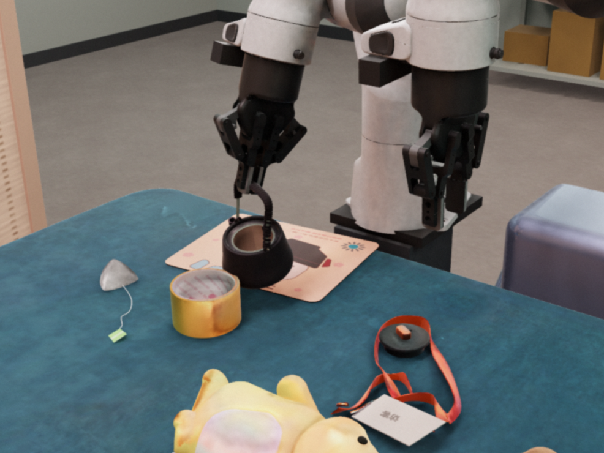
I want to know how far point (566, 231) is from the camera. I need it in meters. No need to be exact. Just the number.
1.3
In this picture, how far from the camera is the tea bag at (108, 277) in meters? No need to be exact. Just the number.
1.2
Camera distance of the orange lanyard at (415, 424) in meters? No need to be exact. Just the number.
0.9
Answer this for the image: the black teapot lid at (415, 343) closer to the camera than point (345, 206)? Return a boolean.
True
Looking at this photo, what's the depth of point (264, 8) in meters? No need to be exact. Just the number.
1.0
